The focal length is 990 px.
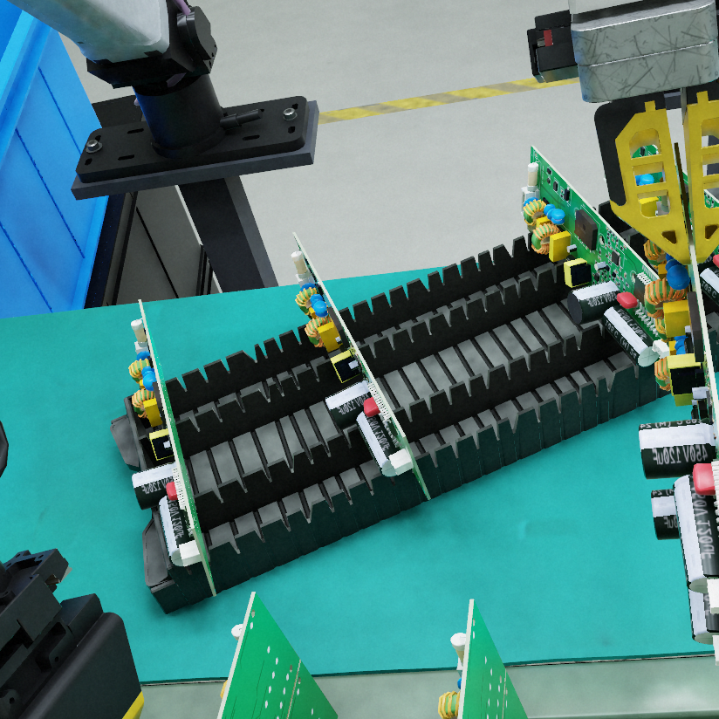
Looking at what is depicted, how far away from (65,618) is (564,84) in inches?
75.04

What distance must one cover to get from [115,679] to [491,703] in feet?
0.504

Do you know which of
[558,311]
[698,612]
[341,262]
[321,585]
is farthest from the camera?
[341,262]

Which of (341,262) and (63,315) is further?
(341,262)

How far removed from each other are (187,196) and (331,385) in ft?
1.064

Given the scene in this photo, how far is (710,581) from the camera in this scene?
33.0 centimetres

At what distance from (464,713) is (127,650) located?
0.506 feet

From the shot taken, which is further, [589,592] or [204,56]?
[204,56]

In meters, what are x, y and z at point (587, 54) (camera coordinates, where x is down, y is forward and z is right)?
(-0.091, 0.293, 0.068)

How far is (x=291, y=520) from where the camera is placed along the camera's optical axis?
0.540 metres

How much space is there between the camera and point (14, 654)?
38.2 cm

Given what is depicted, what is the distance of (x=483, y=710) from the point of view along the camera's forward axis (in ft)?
1.214

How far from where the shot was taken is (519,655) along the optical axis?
49.4 cm

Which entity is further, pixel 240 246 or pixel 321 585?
pixel 240 246

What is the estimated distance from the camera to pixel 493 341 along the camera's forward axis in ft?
2.079

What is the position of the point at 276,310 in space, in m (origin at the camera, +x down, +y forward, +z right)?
(-0.035, 0.712, -0.060)

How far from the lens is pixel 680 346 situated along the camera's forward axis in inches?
17.39

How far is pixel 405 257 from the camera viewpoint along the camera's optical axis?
1812 mm

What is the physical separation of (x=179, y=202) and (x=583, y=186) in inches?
31.90

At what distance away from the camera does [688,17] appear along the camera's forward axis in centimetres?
28.1

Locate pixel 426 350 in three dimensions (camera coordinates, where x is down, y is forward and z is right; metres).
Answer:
(-0.006, 0.633, 0.043)

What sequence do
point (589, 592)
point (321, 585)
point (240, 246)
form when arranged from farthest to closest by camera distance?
point (240, 246)
point (321, 585)
point (589, 592)

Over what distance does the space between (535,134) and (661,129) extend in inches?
66.92
